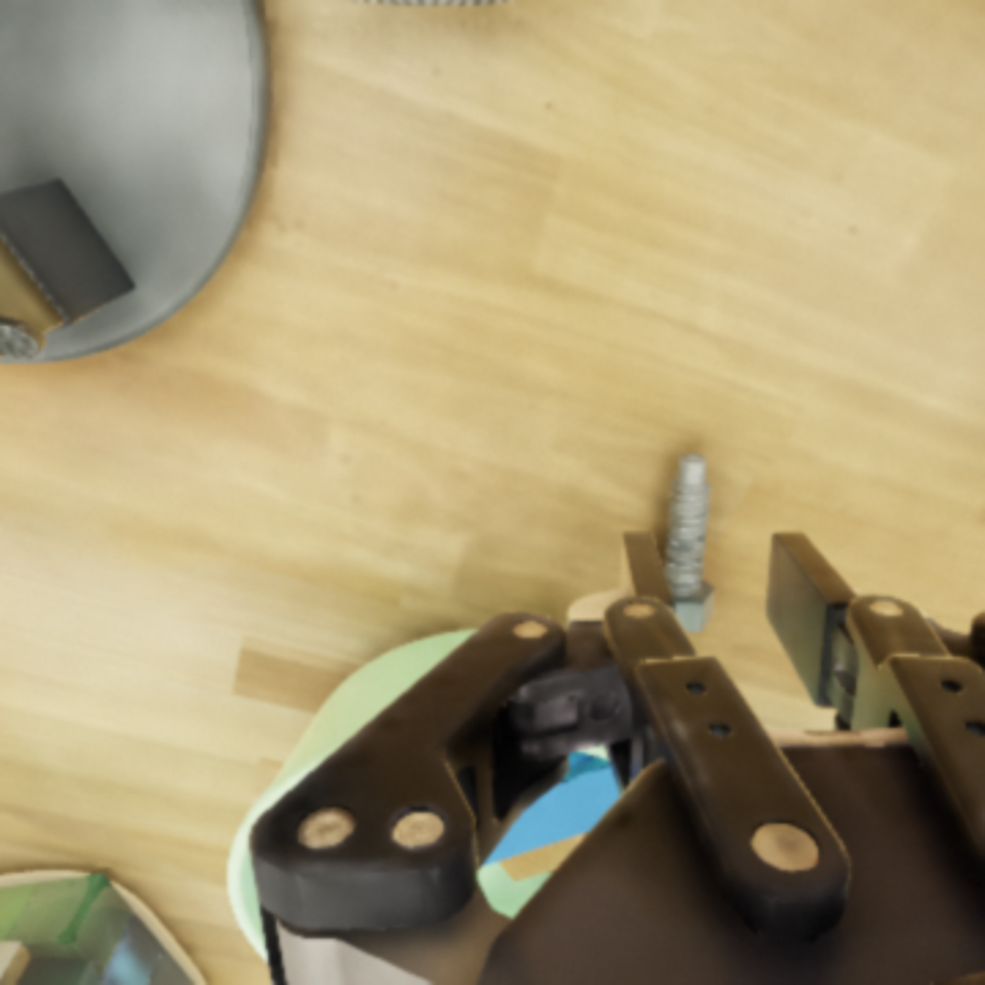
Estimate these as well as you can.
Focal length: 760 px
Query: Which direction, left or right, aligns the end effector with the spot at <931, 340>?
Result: Right.
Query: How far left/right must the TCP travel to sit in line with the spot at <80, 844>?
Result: 8.8 in to the left.
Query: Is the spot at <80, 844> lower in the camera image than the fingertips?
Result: Yes.
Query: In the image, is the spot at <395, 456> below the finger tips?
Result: No.
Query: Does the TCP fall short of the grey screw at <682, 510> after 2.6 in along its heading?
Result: No.
